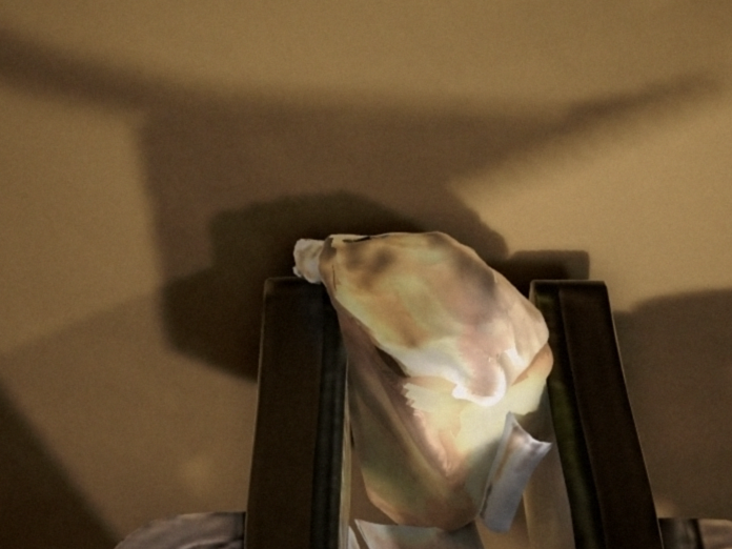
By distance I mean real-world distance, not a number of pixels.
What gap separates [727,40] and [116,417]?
74 millimetres

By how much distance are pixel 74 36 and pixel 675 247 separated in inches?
2.31

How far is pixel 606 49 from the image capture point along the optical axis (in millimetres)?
108

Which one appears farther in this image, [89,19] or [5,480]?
[5,480]

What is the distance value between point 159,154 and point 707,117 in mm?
49

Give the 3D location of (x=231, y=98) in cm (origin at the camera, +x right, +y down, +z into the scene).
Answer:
(-1.2, -1.5, 11.2)

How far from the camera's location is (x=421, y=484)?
0.376ft

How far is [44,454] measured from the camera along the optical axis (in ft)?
0.467

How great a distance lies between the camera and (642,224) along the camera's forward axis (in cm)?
12.0

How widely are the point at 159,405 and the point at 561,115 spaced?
0.054 meters

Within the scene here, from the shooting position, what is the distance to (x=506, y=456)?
0.108 metres

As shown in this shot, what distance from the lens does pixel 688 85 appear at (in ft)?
0.361

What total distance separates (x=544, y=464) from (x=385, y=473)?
0.053 feet

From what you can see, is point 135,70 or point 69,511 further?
point 69,511

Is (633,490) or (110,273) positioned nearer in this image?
(633,490)

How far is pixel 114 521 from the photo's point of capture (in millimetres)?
150

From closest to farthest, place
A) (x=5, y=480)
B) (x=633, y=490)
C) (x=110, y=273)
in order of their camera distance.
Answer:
(x=633, y=490) < (x=110, y=273) < (x=5, y=480)

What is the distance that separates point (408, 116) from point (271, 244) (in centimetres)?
2.0

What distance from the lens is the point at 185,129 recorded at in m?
0.114

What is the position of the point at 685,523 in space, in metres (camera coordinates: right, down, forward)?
(0.025, 0.020, 0.101)

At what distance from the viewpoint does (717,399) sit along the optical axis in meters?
0.136

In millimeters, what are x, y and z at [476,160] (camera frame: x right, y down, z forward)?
(10, -10, 116)

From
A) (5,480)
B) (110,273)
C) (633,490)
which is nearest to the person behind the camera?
(633,490)
